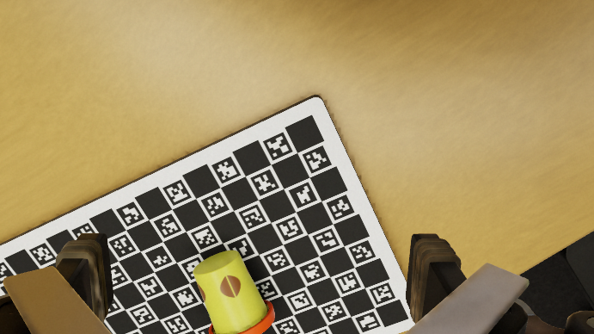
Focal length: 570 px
To reach the yellow tub at (235, 306), the hand has to go left.
The TCP, moving up or down in the tool frame to center on the yellow tub at (235, 306), needs to go 13.6 centimetres down.
In the photo, the surface at (547, 0) is found to the right of the gripper.
In image space, the end effector points at the surface at (547, 0) after moving up.
Counting only the direction the gripper points, the yellow tub at (235, 306) is ahead of the jaw tips by 18.7 centimetres.
The separation between the fingertips and the surface at (78, 201) measures 28.5 centimetres.
The lateral move that lines the hand up with the surface at (199, 145) is 4.5 centimetres to the left.
